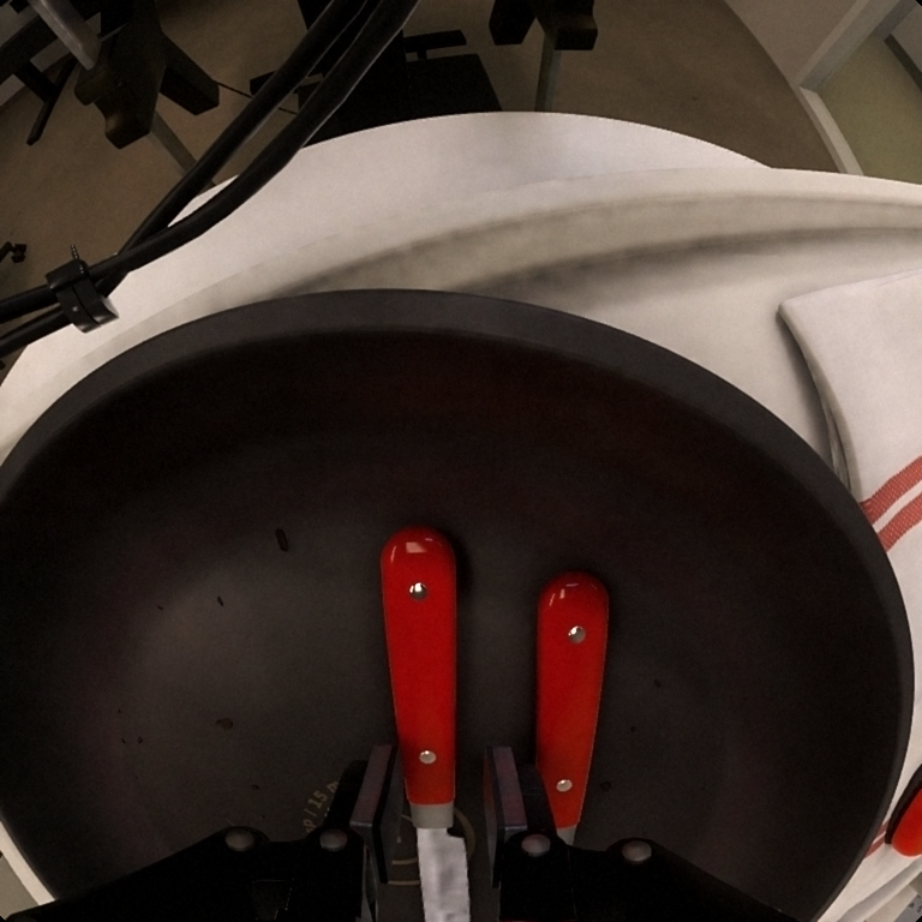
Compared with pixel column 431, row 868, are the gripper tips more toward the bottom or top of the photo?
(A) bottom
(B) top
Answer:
(B) top
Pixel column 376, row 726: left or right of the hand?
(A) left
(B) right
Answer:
(A) left
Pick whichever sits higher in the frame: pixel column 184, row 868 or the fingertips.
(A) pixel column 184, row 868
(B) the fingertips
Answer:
(B) the fingertips
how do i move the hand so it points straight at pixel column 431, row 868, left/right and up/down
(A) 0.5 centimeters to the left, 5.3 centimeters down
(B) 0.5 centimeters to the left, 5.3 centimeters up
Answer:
(A) 0.5 centimeters to the left, 5.3 centimeters down
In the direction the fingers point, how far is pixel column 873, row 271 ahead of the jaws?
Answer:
1.4 centimeters
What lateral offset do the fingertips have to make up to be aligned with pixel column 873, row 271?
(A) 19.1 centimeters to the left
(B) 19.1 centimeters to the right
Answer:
(B) 19.1 centimeters to the right
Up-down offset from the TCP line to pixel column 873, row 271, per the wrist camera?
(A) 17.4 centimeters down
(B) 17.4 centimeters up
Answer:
(B) 17.4 centimeters up
